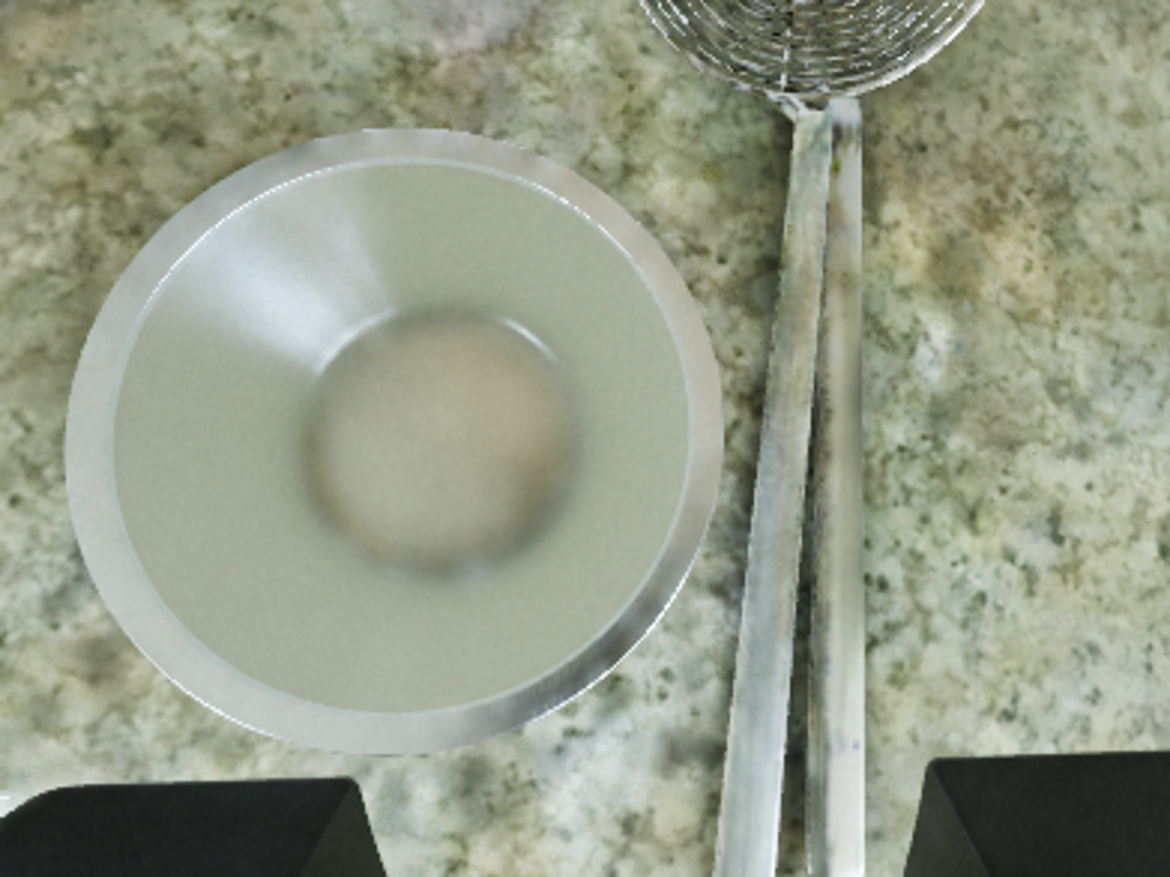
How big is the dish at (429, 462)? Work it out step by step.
True span ≈ 14.0 cm
Opposite edges: (66, 442), (724, 442)
Apparent span = 724 - 66 = 658 px
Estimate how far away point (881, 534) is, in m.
0.243
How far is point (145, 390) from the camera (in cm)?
17.2
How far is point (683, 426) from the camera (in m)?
0.188
